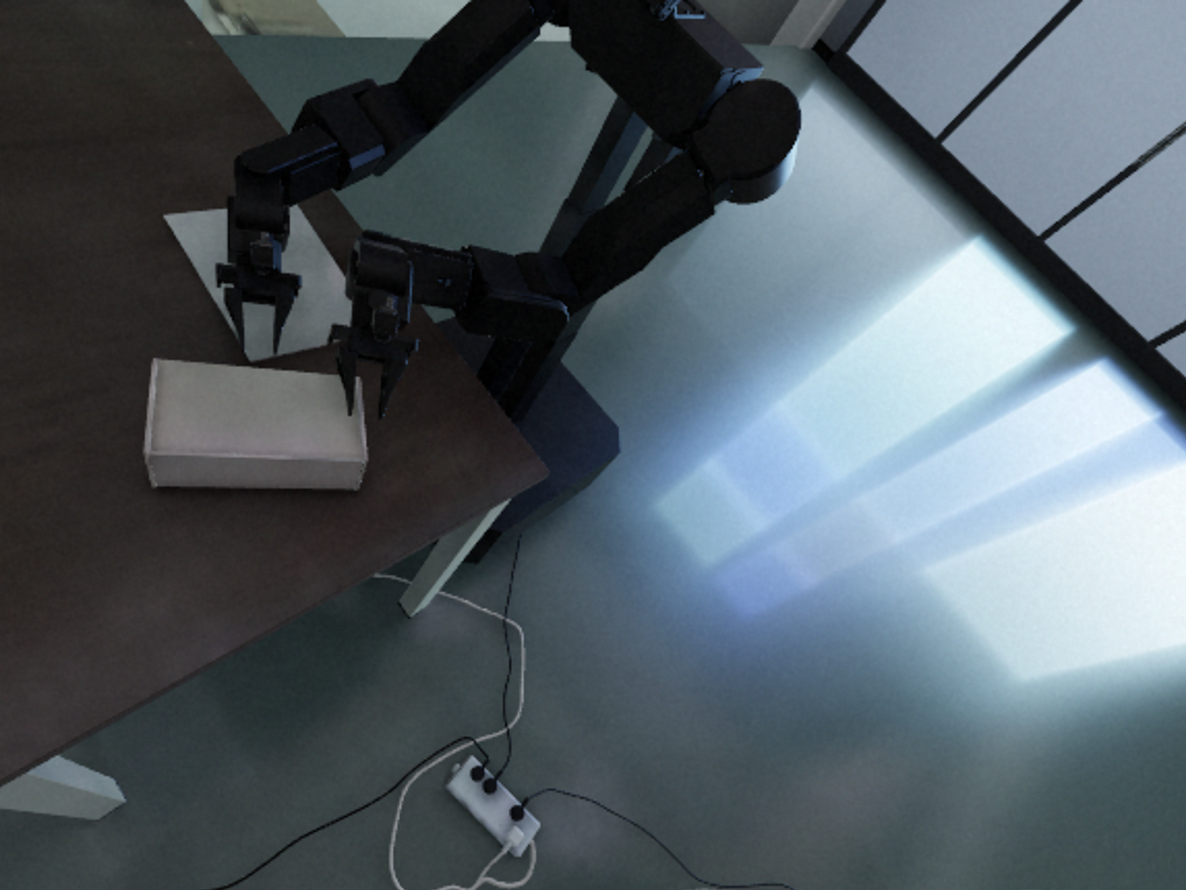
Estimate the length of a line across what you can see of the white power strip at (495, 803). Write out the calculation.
Physical span ≈ 23.0 cm
Endpoints: (461, 764), (529, 842)
Span in the image = √((529 − 461)² + (842 − 764)²) = 103 px
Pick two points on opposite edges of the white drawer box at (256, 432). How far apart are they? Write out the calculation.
Physical span ≈ 15.6 cm
Endpoints: (252, 488), (262, 368)
Span in the image = √((262 − 252)² + (488 − 368)²) = 120 px
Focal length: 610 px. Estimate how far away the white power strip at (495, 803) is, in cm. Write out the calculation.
Depth = focal length × physical span ÷ span in the image = 610 × 23.0 ÷ 103 = 136.2 cm
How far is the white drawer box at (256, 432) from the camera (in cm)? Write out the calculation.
Depth = focal length × physical span ÷ span in the image = 610 × 15.6 ÷ 120 = 79.3 cm
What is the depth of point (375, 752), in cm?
138.0
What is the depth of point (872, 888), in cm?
169.3
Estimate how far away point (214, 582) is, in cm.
71.7
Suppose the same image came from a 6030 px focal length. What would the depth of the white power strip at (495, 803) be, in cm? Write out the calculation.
Depth = focal length × physical span ÷ span in the image = 6030 × 23.0 ÷ 103 = 1346.5 cm
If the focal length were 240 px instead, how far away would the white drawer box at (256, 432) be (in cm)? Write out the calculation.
Depth = focal length × physical span ÷ span in the image = 240 × 15.6 ÷ 120 = 31.2 cm
